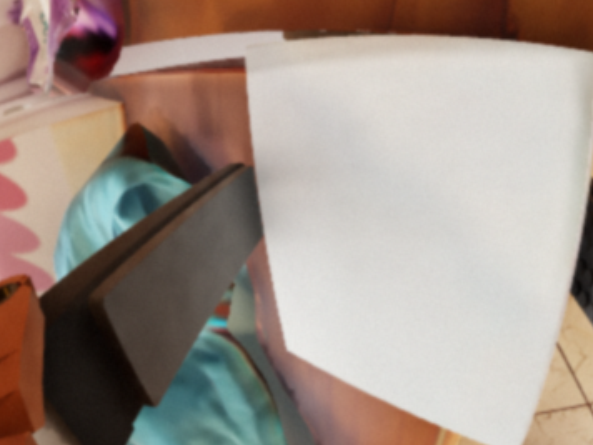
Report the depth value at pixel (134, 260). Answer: 5.4cm
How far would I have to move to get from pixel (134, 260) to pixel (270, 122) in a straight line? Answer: 4.7cm
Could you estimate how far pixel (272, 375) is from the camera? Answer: 15.7cm
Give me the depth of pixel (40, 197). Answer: 17.0cm
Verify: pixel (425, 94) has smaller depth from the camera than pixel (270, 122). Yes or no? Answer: yes
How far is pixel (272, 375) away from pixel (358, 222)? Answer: 10.7cm
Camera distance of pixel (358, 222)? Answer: 7.7cm
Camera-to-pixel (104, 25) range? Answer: 19.7cm
